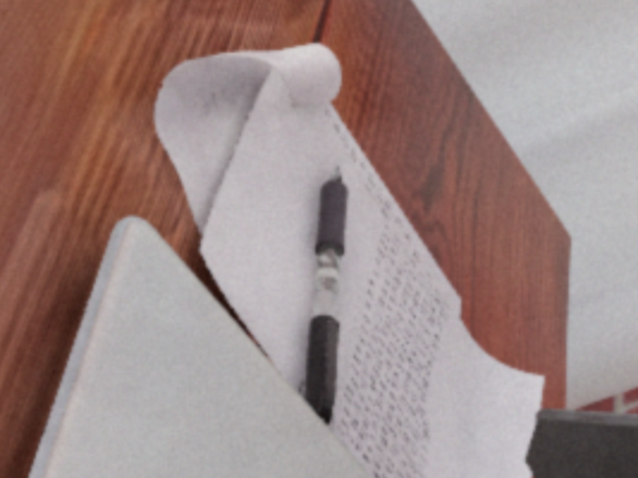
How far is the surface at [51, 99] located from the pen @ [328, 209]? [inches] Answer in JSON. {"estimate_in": 6.1}
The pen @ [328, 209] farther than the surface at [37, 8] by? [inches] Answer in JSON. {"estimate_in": 4.2}
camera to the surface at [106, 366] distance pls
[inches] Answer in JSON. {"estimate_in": 18.3}
